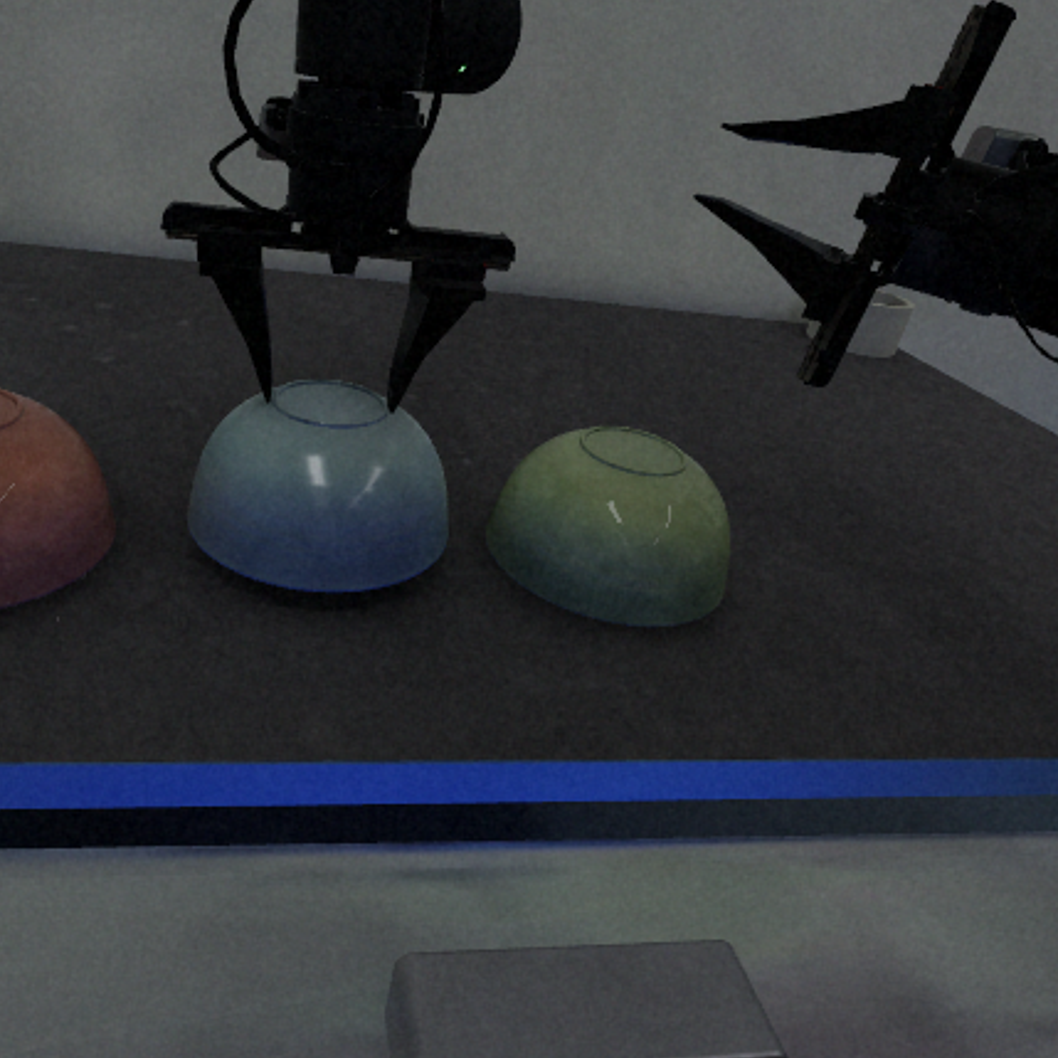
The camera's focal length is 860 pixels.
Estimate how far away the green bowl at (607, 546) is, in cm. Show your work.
Physical span: about 13.3 cm
Opposite edges: (513, 473), (724, 579)
Span in pixels = sqrt((724 - 513)^2 + (579 - 473)^2) = 236 px
Distance from the camera = focal length * physical span / span in pixels = 860 * 13.3 / 236 = 48.5 cm
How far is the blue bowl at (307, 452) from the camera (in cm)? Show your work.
Physical span: about 13.3 cm
Opposite edges: (192, 485), (446, 485)
Span in pixels = 446 - 192 = 254 px
Distance from the camera = focal length * physical span / span in pixels = 860 * 13.3 / 254 = 45.0 cm
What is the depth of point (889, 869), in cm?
34.7
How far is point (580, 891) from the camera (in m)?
0.317
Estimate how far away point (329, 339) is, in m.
0.821
